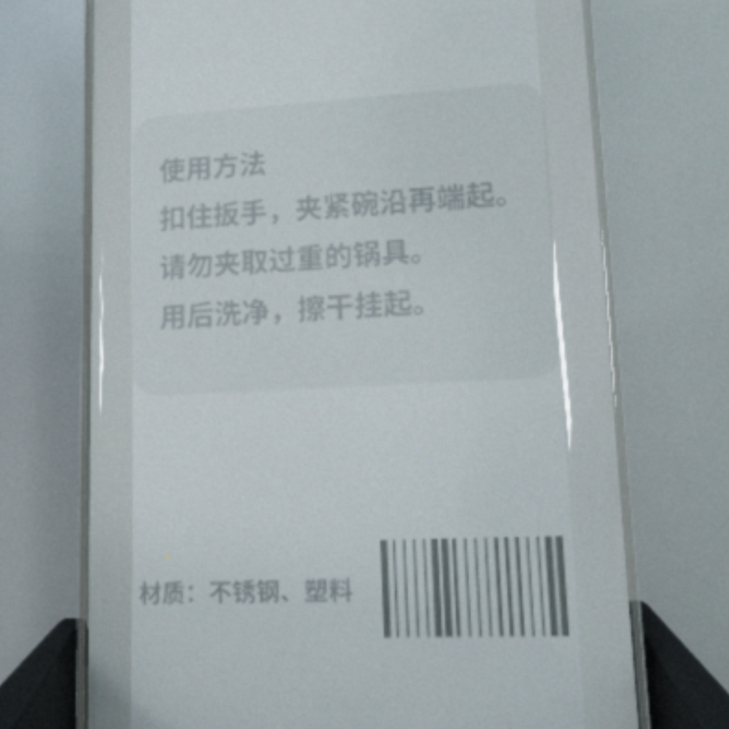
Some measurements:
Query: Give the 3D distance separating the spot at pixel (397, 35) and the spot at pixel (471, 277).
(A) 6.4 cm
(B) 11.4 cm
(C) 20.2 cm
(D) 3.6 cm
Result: D
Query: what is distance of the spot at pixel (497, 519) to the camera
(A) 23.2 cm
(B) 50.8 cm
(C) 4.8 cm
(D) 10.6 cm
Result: D
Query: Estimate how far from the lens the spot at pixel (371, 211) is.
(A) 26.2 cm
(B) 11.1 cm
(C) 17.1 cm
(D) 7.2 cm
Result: B
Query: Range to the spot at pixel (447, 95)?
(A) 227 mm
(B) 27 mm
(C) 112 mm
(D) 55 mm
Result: C
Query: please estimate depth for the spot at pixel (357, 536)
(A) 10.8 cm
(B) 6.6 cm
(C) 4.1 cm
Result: A
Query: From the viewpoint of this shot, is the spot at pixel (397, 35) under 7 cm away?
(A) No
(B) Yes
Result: A
